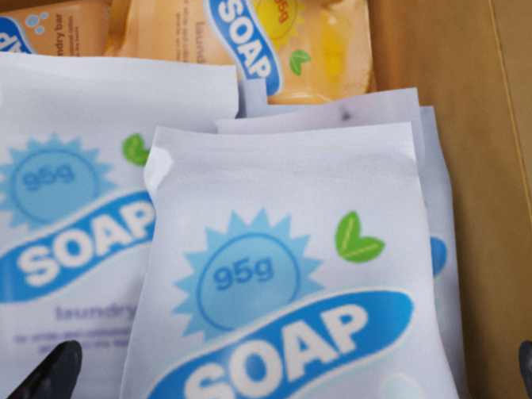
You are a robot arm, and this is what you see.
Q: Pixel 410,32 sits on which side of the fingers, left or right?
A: right
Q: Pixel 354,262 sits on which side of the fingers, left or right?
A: right
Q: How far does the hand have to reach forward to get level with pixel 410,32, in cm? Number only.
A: 15
